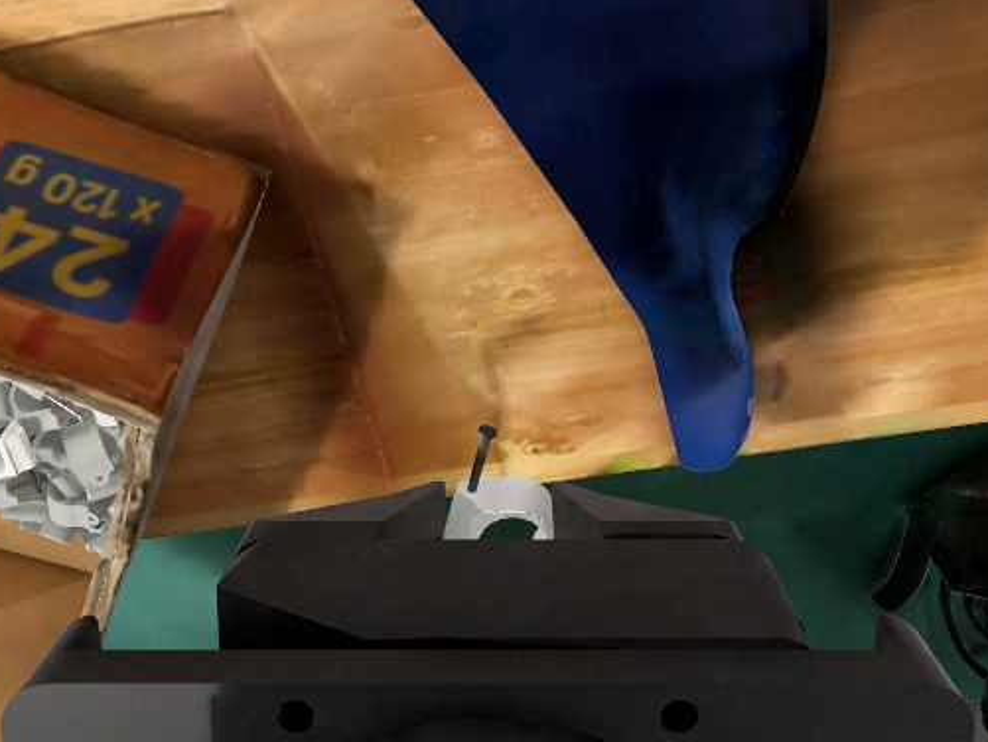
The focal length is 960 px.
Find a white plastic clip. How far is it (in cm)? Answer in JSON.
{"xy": [521, 502], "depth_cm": 19.4}
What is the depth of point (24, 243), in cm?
23.7
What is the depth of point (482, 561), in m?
0.122
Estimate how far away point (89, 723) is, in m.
0.101
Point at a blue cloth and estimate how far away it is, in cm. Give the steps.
Location: (710, 54)
Edge pixels: (542, 172), (828, 0)
Size in pixels = sqrt((828 - 542)**2 + (172 - 0)**2) = 334 px
Physical size ~ 9.7 cm
Distance = focal length * physical size / size in pixels = 960 * 9.7 / 334 = 27.9 cm
